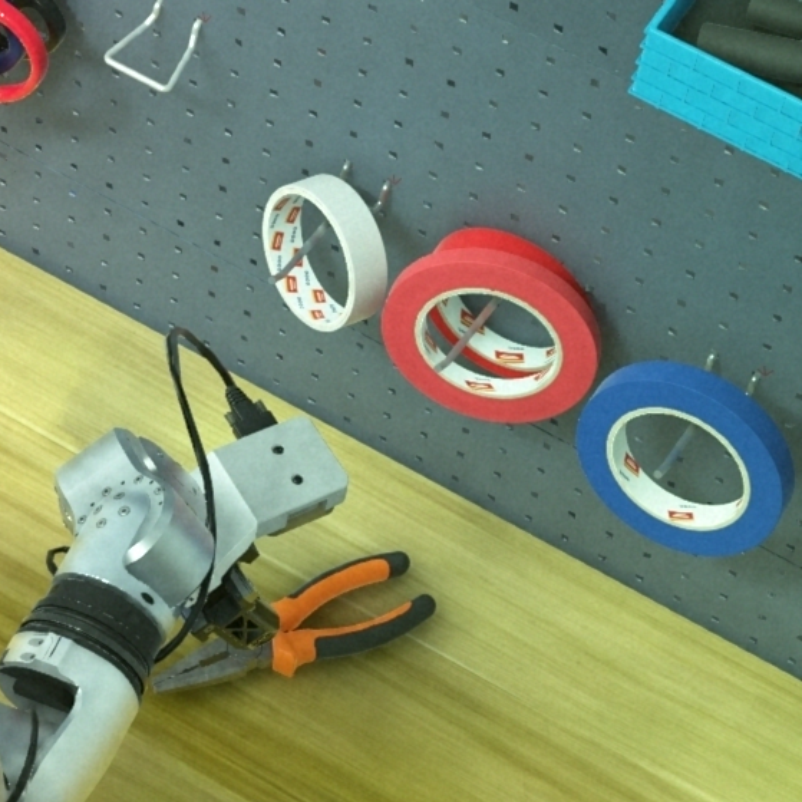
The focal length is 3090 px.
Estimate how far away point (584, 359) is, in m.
1.59
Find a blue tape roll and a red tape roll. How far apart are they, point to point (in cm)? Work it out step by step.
Blue tape roll: at (753, 527), depth ≈ 156.0 cm
Red tape roll: at (563, 390), depth ≈ 160.9 cm
Offset in the image plane ≈ 11.5 cm
Depth offset = 160.9 - 156.0 = 4.9 cm
Total distance = √(offset in the image plane² + depth offset²) = √(11.5² + 4.9²) = 12.5 cm
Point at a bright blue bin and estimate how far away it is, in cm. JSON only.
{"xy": [735, 121], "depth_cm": 134.0}
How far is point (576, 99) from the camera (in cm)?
149.2
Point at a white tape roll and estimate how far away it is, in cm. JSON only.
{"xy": [365, 297], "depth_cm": 160.3}
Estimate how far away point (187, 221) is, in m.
1.74
